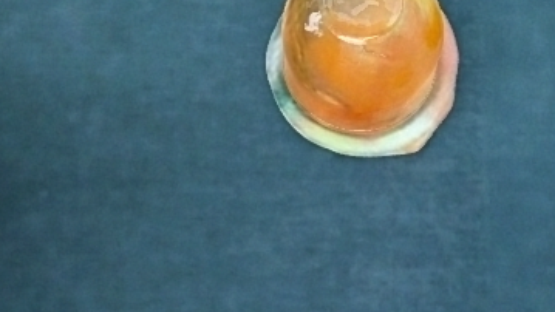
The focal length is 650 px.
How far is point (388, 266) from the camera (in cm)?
30.4
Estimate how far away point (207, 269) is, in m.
0.303
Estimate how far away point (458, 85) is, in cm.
31.5
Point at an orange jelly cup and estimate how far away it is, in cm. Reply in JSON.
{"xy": [367, 47], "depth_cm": 25.7}
